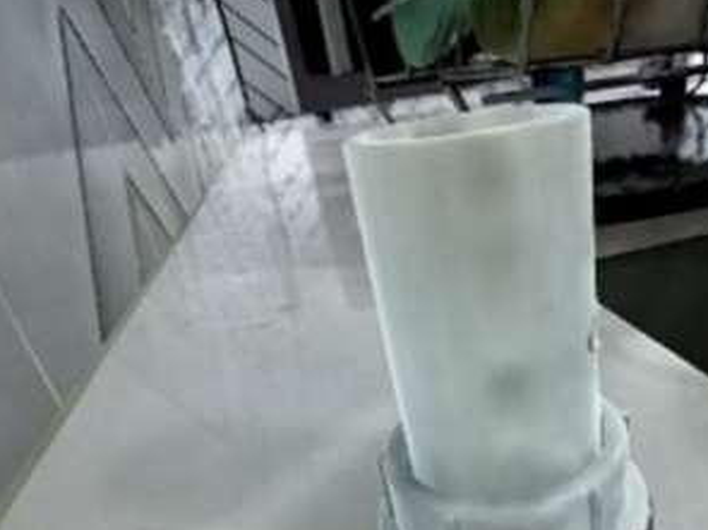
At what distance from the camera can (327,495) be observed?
104 mm

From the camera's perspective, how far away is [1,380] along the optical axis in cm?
14.4

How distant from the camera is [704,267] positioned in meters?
0.252

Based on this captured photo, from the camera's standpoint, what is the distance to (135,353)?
0.643ft

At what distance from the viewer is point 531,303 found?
0.063 metres

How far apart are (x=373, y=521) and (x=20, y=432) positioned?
91mm

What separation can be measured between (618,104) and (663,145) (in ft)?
0.900

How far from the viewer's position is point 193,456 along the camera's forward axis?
128 mm

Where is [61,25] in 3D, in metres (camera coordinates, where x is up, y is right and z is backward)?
(0.088, -0.107, -0.275)

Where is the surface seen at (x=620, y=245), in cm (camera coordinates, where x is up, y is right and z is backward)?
(0.8, 12.0, -24.6)

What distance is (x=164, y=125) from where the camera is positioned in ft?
1.400

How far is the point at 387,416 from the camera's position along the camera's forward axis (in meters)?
0.125

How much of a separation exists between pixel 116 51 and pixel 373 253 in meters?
0.325

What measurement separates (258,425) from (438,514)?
2.79 inches

